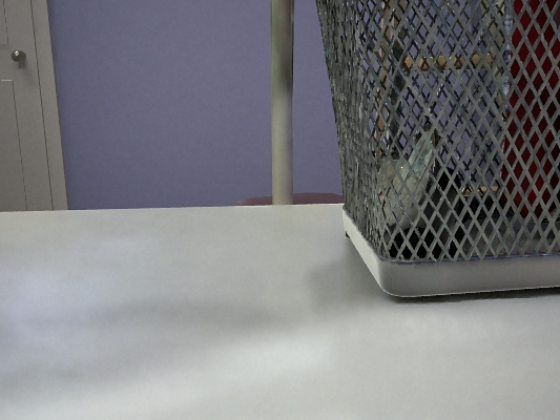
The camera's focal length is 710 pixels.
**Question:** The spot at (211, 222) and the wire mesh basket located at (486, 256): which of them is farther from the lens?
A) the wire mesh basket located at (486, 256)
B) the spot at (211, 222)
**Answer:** B)

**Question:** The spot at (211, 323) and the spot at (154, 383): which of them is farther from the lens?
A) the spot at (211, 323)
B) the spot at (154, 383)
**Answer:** A)

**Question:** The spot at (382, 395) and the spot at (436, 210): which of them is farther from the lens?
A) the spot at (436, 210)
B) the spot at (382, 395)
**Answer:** A)

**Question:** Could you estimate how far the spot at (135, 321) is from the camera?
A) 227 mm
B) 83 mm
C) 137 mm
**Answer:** C)

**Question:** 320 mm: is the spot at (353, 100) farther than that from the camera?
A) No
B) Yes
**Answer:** A)

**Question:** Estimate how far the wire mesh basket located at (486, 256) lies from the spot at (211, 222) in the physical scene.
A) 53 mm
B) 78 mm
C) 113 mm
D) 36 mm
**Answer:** C)

